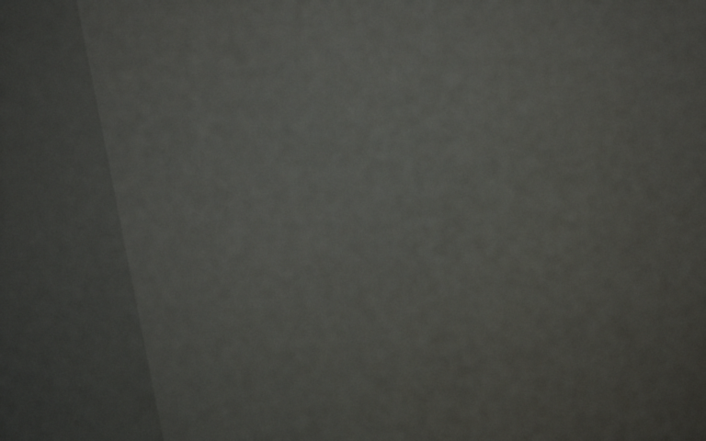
what is distance between pixel (10,352) and pixel (186,84)
(A) 0.43m
(B) 0.16m
(C) 0.72m
(D) 0.26m
Answer: C
Depth to pixel (291,426), please.
(A) 6.27m
(B) 2.02m
(C) 3.55m
Answer: B
What's the depth of pixel (457,406) in this frame?
(A) 1.90m
(B) 0.92m
Answer: A
Say which is more distant from the camera: pixel (10,352) or pixel (613,62).
(A) pixel (613,62)
(B) pixel (10,352)
Answer: B
What is the distance between the camera and pixel (301,415)?
(A) 3.09m
(B) 2.00m
Answer: B
Report the depth value at pixel (276,60).
(A) 1.77m
(B) 0.89m
(C) 1.25m
Answer: A
